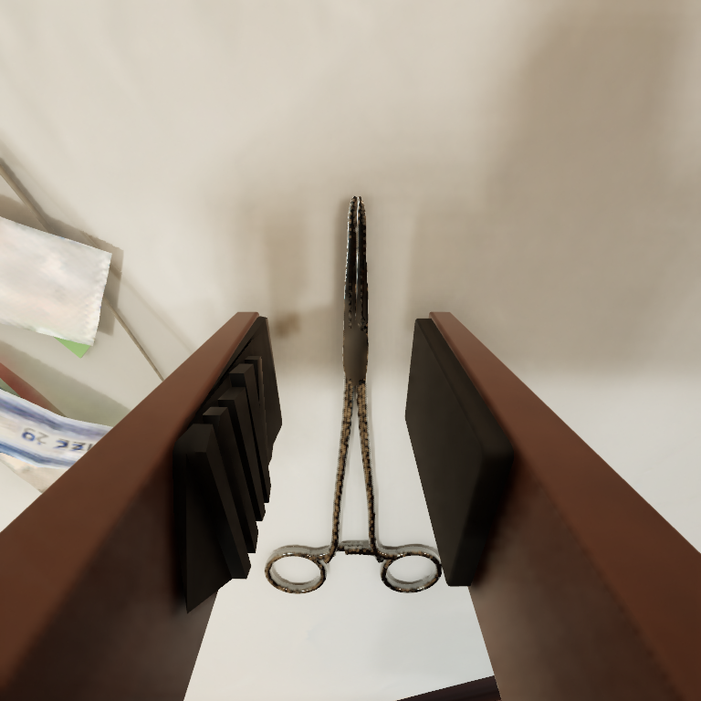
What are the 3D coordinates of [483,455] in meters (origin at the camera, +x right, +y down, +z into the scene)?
(0.013, 0.010, 0.031)

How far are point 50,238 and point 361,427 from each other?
9.0 centimetres

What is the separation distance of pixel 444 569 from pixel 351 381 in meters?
0.05

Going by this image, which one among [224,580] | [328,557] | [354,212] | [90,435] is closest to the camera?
[224,580]

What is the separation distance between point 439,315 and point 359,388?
0.126ft

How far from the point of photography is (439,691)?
4.082 ft

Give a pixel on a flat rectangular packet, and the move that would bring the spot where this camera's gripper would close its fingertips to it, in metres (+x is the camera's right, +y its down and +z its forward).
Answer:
(38, 267), offset (-0.070, -0.023, 0.004)

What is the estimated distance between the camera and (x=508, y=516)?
0.03 meters

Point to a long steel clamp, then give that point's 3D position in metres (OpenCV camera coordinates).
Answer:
[358, 277], at (0.002, -0.018, 0.076)

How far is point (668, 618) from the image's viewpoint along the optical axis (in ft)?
0.06

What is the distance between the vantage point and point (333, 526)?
4.76 inches

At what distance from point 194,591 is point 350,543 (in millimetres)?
112

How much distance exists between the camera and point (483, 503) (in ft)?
0.11

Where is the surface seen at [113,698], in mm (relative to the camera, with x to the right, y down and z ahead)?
(-18, 26, 23)

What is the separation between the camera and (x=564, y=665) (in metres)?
0.02

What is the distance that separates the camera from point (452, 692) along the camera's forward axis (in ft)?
4.01

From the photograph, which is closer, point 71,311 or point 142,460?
point 142,460

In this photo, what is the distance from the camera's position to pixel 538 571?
27 millimetres

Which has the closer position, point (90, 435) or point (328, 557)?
point (90, 435)
